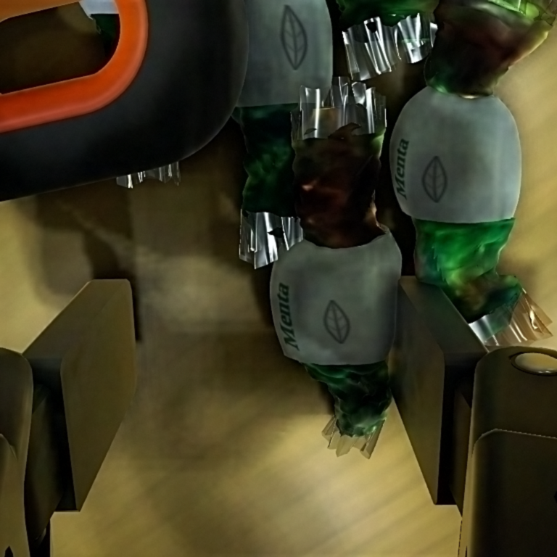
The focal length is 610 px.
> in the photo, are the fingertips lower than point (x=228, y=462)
no
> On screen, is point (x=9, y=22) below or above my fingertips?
above
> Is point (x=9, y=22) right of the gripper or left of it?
left
